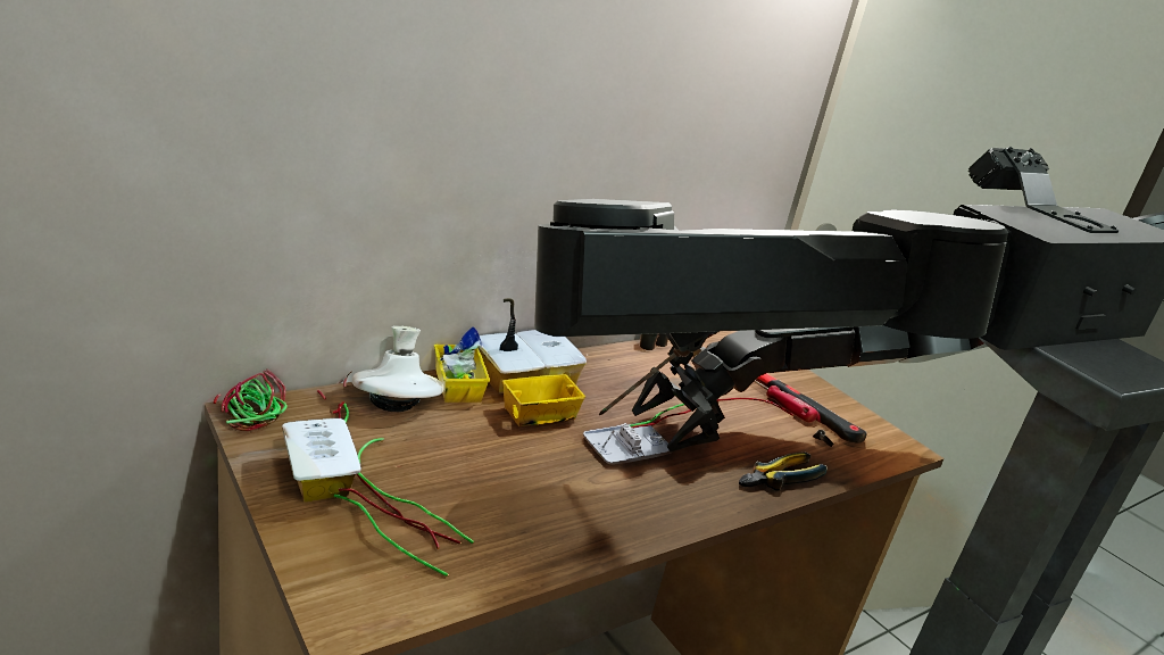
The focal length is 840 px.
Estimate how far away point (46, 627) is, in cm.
121.3
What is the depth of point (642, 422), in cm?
133.3
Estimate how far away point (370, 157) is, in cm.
115.9
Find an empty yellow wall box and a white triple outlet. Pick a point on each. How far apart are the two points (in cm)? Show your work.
Empty yellow wall box: at (522, 396), depth ≈ 132.7 cm
White triple outlet: at (315, 450), depth ≈ 105.5 cm
Gap in the image plane ≈ 24.6 cm
Depth gap = 132.7 − 105.5 = 27.2 cm
Total distance = √(gap in the image plane² + depth gap²) = √(24.6² + 27.2²) = 36.7 cm
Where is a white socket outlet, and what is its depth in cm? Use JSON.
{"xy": [624, 436], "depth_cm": 127.7}
